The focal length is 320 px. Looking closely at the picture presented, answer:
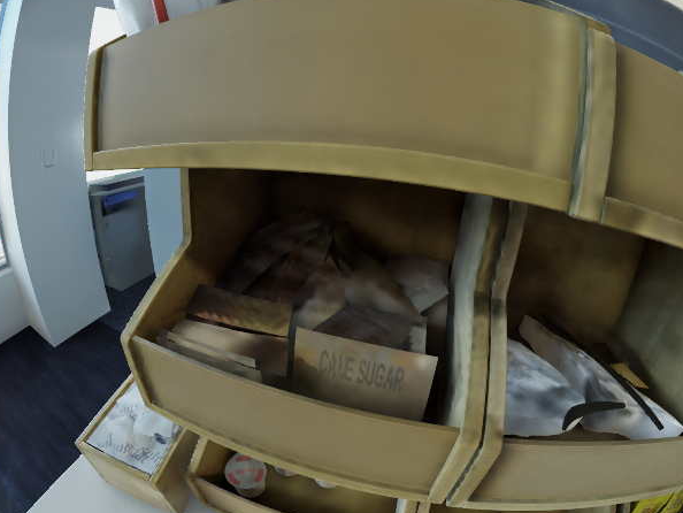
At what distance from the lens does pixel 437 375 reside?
150mm

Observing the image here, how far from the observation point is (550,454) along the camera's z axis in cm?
8.5

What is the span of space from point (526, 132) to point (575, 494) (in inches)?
6.14

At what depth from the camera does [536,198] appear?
6.2 cm

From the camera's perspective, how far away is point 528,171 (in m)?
0.061

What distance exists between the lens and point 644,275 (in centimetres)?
16.9

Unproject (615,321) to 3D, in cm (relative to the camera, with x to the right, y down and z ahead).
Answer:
(23.8, 5.4, 19.9)

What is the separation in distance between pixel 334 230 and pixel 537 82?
16.7 cm

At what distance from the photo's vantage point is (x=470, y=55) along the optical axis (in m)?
0.059

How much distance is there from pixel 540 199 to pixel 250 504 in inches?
9.23

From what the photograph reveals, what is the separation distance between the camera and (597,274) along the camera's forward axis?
7.65 inches

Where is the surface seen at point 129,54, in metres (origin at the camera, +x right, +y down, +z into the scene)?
(-0.076, -0.073, 0.080)

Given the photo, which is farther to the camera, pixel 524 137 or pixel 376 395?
pixel 376 395

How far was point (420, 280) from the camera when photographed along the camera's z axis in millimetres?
201

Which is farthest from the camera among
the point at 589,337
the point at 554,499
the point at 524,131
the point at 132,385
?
the point at 132,385

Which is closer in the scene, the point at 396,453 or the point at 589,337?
the point at 396,453

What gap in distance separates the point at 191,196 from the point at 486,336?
0.162 m
